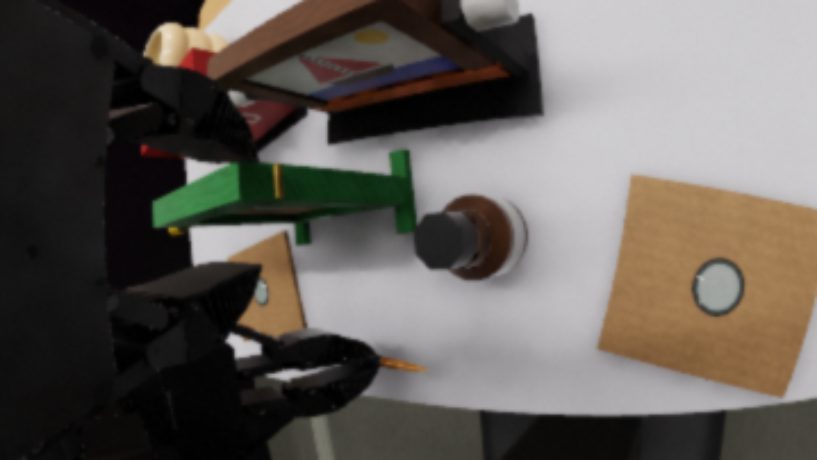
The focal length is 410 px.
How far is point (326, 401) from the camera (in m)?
0.269
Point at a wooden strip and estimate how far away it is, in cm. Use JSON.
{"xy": [394, 92], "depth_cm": 28.1}
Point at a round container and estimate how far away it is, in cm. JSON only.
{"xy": [497, 228], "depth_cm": 22.6}
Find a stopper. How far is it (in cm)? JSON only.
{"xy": [440, 251], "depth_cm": 21.3}
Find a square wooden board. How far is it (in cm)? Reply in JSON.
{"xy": [697, 251], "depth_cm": 17.6}
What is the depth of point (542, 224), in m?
0.243
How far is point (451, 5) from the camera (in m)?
0.170
